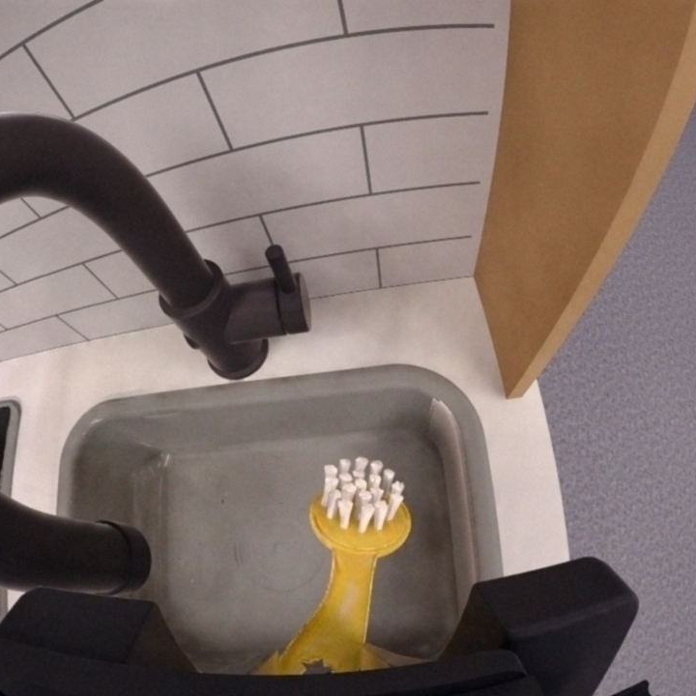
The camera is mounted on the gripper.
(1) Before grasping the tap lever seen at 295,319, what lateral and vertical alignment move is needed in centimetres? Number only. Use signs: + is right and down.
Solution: -0.8, -11.0
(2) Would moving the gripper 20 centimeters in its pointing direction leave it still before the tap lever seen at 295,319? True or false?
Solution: False
